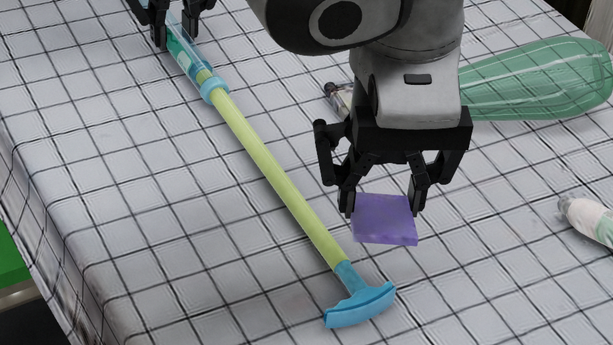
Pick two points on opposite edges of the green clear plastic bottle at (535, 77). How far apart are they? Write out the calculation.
Real size: about 8.9 cm
Edges: (530, 42), (541, 120)
Apparent size = sqrt((541 - 530)^2 + (120 - 42)^2) = 79 px
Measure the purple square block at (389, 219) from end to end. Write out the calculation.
Real size: about 5.8 cm
Edges: (350, 216), (414, 221)
Apparent size = sqrt((414 - 350)^2 + (221 - 216)^2) = 64 px
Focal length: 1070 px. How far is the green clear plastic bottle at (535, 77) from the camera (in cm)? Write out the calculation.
Distance from the camera = focal length * real size / apparent size = 1070 * 8.9 / 79 = 120.5 cm
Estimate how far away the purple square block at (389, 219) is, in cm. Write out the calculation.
Distance from the camera = focal length * real size / apparent size = 1070 * 5.8 / 64 = 97.0 cm
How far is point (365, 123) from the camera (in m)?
0.822
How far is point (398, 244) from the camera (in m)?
0.965
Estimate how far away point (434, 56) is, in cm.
82.6
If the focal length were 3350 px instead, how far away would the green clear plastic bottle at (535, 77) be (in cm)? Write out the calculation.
Distance from the camera = focal length * real size / apparent size = 3350 * 8.9 / 79 = 377.4 cm
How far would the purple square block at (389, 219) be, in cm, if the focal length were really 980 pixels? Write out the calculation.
Distance from the camera = focal length * real size / apparent size = 980 * 5.8 / 64 = 88.8 cm
